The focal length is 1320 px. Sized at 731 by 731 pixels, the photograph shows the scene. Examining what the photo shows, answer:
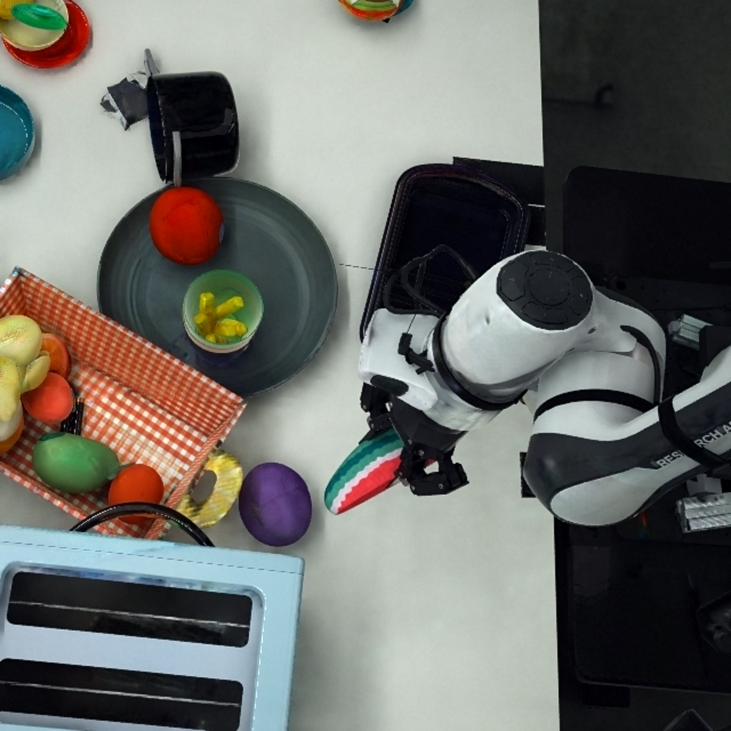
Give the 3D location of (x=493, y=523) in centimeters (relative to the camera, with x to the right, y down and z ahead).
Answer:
(13.4, 16.6, 138.3)

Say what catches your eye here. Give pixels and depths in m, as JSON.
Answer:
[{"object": "black pot", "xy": [183, 135], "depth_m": 1.357}, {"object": "red round toy fruit", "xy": [189, 231], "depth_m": 1.354}, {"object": "purple toy fruit", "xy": [286, 495], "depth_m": 1.300}, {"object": "toy watermelon slice", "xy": [384, 459], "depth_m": 1.237}, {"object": "green toy fruit", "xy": [63, 458], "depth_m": 1.283}]

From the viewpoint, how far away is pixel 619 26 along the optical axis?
2.529 metres

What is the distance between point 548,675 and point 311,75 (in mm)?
715

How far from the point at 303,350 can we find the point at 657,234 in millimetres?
470

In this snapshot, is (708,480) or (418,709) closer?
(418,709)

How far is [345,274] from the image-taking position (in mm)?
1446

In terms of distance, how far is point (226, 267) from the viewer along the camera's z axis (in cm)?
142.3

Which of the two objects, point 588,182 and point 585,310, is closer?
point 585,310

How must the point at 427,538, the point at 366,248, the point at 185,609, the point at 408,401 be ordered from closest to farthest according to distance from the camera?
the point at 408,401, the point at 185,609, the point at 427,538, the point at 366,248

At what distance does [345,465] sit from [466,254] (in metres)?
0.343

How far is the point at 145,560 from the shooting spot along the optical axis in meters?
1.121

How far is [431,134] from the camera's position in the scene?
1.515m

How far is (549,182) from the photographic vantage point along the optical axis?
7.887 ft

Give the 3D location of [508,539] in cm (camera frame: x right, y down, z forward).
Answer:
(15.0, 18.2, 138.0)

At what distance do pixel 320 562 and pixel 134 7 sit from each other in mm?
669

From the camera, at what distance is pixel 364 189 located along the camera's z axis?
1.481 metres

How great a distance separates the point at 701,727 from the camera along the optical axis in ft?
3.033
